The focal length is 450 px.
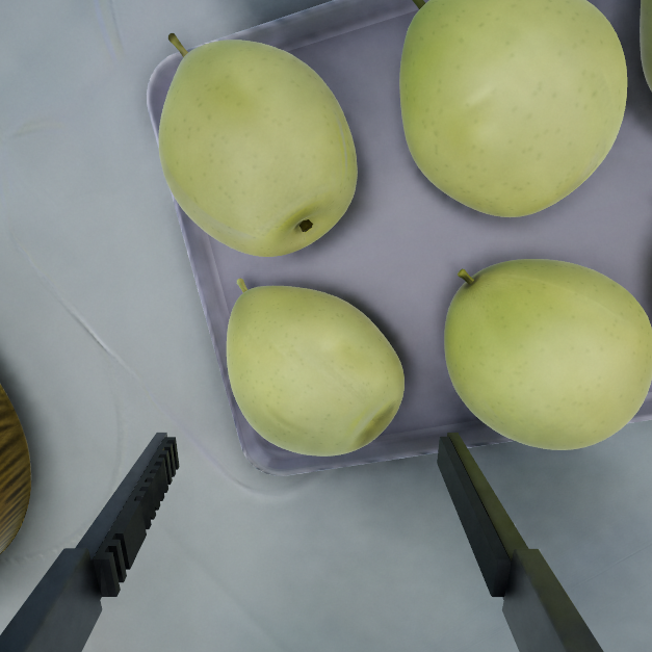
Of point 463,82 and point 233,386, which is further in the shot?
point 233,386

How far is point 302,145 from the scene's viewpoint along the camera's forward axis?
15.6 centimetres

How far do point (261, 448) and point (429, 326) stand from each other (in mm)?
116

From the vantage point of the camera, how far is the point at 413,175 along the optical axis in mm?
220

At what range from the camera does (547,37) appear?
13.9 cm

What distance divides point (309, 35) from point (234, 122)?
94mm

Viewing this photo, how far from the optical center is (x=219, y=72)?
15.6 centimetres

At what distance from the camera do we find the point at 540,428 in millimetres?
167

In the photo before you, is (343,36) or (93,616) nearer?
(93,616)

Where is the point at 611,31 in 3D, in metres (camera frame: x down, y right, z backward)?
(-0.093, 0.091, -0.146)

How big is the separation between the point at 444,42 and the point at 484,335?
10.1 centimetres

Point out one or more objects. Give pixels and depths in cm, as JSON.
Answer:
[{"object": "pale yellow pear", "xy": [251, 173], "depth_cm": 15.4}]

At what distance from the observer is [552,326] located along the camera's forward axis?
0.519 feet

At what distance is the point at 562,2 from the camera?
142 millimetres

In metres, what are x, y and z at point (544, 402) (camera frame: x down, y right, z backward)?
(0.028, 0.078, -0.160)

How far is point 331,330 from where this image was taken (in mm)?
174

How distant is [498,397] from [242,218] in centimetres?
11.6

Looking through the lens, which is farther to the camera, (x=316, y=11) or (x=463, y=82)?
(x=316, y=11)
